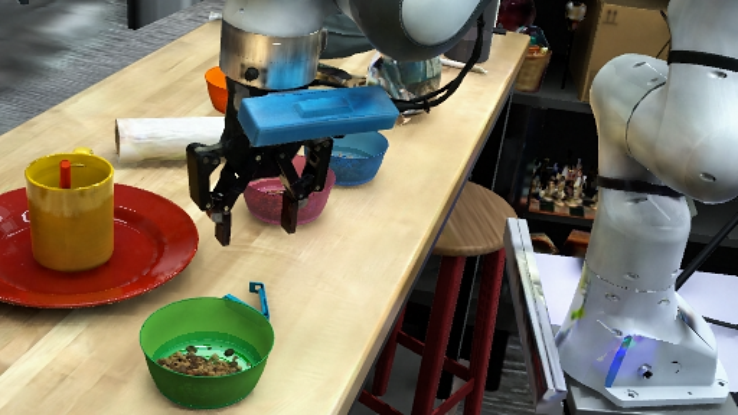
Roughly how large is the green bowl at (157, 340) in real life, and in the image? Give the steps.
Actual size ≈ 11.3 cm
Edges: (144, 353), (269, 353)
Size in the image = 269 - 144 = 125 px
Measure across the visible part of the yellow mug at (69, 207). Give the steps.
Actual size ≈ 12.9 cm
Edges: (69, 152), (69, 272)
Size in the image = 272 - 152 = 120 px
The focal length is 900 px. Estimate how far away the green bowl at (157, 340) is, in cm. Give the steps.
Distance = focal length * actual size / size in the image = 900 * 11.3 / 125 = 81.4 cm
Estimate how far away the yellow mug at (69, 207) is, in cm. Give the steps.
Distance = focal length * actual size / size in the image = 900 * 12.9 / 120 = 96.8 cm
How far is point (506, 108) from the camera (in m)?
1.97
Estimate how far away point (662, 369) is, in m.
1.11
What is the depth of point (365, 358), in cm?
88.6
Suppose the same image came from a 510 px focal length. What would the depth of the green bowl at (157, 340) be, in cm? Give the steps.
Distance = focal length * actual size / size in the image = 510 * 11.3 / 125 = 46.1 cm
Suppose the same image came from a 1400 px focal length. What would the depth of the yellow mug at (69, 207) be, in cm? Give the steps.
Distance = focal length * actual size / size in the image = 1400 * 12.9 / 120 = 150.5 cm
